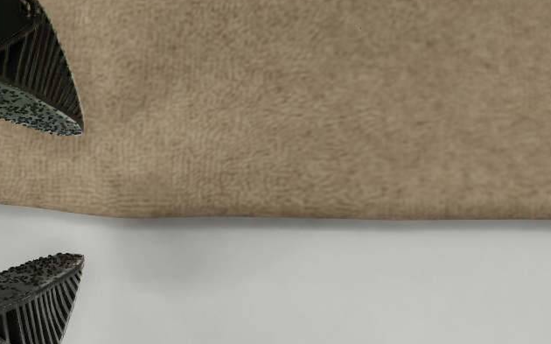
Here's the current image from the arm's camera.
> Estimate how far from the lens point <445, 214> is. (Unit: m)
0.194
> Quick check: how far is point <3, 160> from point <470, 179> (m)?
0.168
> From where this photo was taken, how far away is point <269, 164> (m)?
0.202
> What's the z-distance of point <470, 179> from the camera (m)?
0.195
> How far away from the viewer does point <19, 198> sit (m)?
0.209
